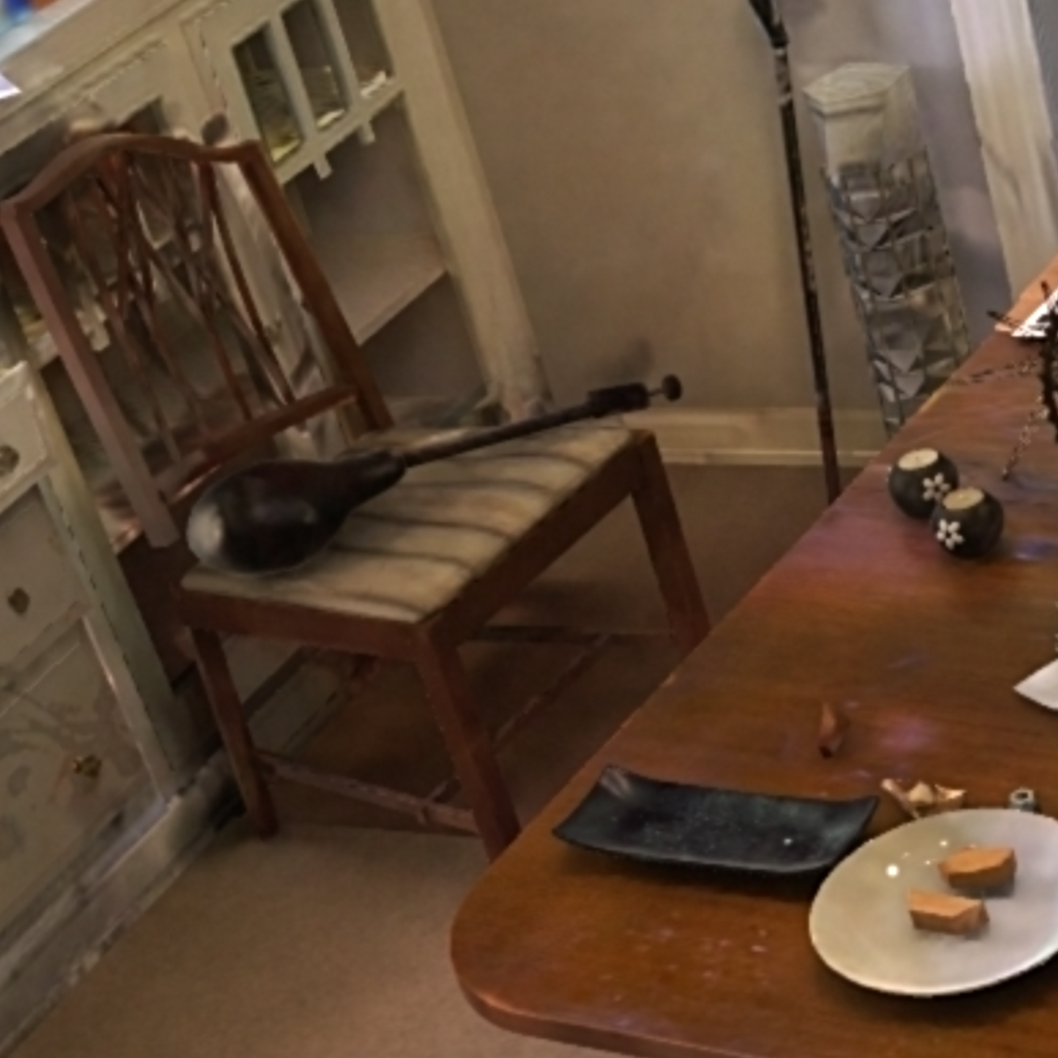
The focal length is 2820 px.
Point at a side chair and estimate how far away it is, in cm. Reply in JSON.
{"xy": [468, 529], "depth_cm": 349.0}
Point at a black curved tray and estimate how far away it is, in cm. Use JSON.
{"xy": [641, 807], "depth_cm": 228.0}
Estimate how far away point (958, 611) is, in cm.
247.5
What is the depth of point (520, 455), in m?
3.63
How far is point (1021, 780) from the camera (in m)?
2.24
